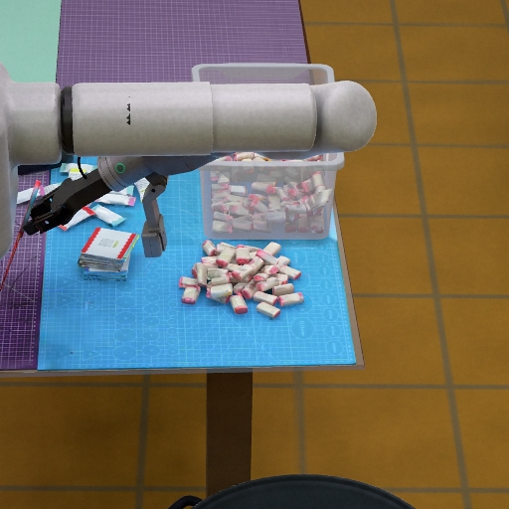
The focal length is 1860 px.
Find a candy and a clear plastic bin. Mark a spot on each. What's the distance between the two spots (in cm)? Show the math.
Candy: at (191, 292), depth: about 273.1 cm
Clear plastic bin: at (230, 202), depth: about 281.5 cm
Offset in the image plane: about 14.6 cm
Depth offset = 281.5 - 273.1 = 8.4 cm
Distance = sqrt(offset in the image plane^2 + depth offset^2) = sqrt(14.6^2 + 8.4^2) = 16.8 cm
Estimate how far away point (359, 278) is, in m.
4.16
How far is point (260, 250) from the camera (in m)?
2.79
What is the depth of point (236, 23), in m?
3.46
